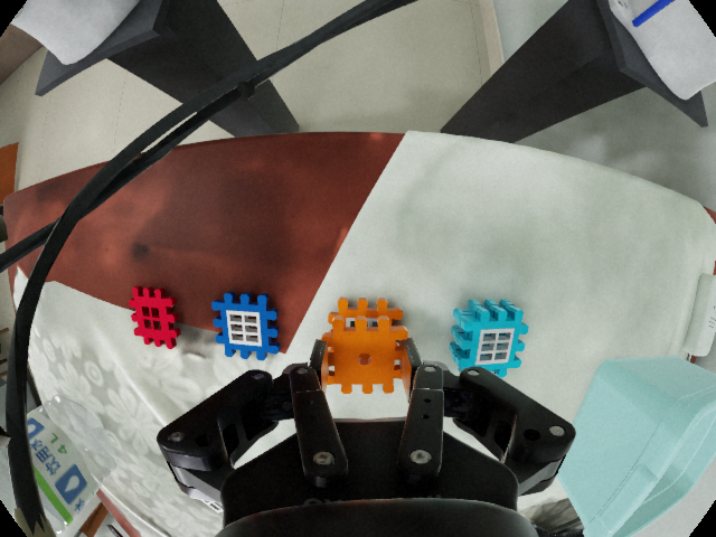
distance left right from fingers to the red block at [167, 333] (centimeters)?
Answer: 15 centimeters to the left.
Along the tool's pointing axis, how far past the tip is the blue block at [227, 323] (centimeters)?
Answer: About 2 centimeters.
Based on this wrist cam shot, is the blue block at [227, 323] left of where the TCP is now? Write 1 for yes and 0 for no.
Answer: 1
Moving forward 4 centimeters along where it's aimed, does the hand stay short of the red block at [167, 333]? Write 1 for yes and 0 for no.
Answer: 0
